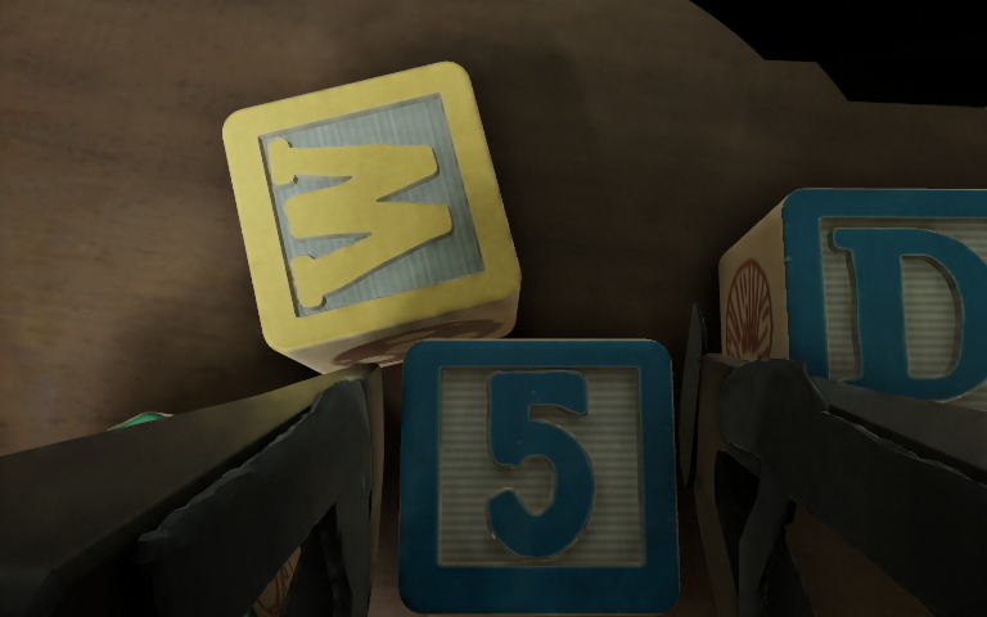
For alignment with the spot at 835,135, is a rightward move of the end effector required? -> yes
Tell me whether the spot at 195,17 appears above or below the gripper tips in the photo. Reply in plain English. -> The spot at 195,17 appears above the gripper tips in the photo.
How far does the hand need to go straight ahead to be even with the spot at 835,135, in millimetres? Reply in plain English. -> The spot at 835,135 lies ahead of the gripper tips, along the gripper axis, by 37 mm.
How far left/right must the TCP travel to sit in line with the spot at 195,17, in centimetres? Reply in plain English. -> The lateral offset of the spot at 195,17 from the gripper fingertips is 5.3 cm to the left.
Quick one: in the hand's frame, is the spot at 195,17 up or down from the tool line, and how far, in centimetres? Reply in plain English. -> For the arm to point straight at the spot at 195,17, its up/down shift in gripper coordinates is 4.4 cm up.
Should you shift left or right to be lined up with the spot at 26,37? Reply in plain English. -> The lateral correction needed for the spot at 26,37 is to the left.
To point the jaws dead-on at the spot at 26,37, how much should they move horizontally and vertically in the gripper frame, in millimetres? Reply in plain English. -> To center the spot at 26,37 on the tool axis, the gripper moves 80 mm to the left and 41 mm up.
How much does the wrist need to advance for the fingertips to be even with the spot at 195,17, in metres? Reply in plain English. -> The remaining forward travel before the fingers are even with the spot at 195,17 is 0.049 m.
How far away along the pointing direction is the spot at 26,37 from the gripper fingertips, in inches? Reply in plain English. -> Depth-wise, along the approach, the spot at 26,37 lies in front of the fingers by 1.9 in.
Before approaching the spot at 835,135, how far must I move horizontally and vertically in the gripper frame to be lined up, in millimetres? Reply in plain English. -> The alignment correction needed for the spot at 835,135 in the end effector's frame is 48 mm to the right and 27 mm up.
